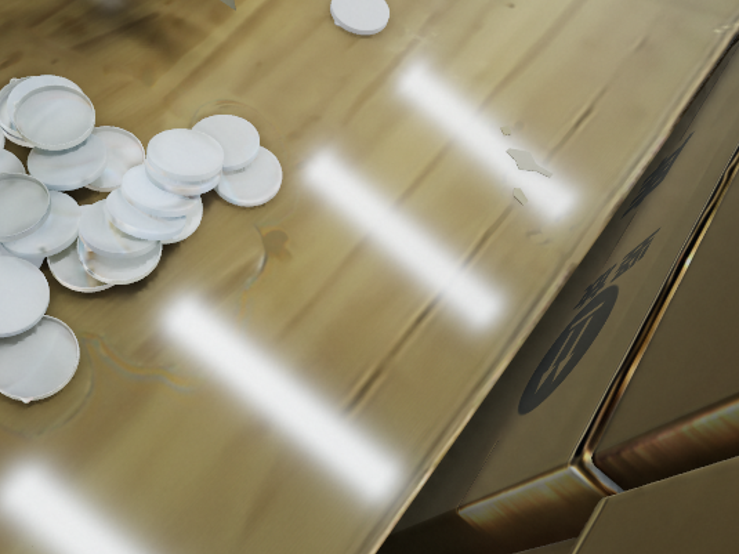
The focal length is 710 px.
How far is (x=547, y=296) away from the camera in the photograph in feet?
1.833

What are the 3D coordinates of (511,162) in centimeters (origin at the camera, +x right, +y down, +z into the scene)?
(12.0, -9.9, 60.9)

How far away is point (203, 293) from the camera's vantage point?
492 mm

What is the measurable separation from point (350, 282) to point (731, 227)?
0.251m

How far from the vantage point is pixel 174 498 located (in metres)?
0.433

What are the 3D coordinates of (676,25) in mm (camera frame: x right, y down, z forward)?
(318, -263, 741)

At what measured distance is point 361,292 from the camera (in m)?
0.522

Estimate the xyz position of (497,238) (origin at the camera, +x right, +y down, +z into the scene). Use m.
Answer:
(0.101, -0.032, 0.571)

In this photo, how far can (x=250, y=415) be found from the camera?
465mm

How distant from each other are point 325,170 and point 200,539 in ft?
0.923

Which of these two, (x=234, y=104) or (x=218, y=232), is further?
(x=234, y=104)

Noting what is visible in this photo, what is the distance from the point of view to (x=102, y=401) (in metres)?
0.446

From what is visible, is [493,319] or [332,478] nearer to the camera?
[332,478]

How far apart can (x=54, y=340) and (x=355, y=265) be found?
21.3cm

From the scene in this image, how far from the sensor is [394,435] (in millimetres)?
482

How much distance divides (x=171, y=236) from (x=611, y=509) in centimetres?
31.6

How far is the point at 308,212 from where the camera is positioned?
54.0cm

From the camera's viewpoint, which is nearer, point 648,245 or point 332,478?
point 332,478

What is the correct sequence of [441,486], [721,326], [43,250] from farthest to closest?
[441,486] → [43,250] → [721,326]

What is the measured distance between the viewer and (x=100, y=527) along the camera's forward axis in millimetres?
416

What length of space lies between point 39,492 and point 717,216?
1.382 ft

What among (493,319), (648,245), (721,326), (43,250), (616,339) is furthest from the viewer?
(493,319)
